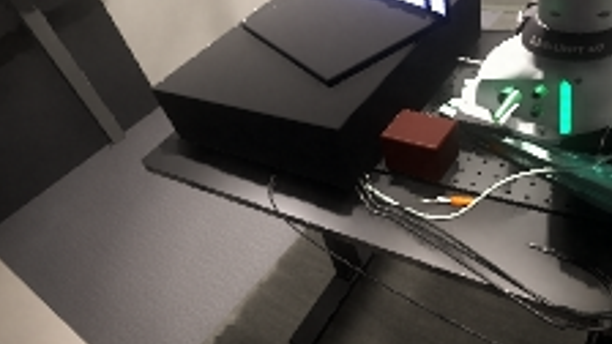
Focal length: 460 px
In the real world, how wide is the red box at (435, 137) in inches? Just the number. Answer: 4.7
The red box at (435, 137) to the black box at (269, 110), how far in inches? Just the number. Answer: 9.9
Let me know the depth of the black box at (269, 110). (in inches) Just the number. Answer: 27.4
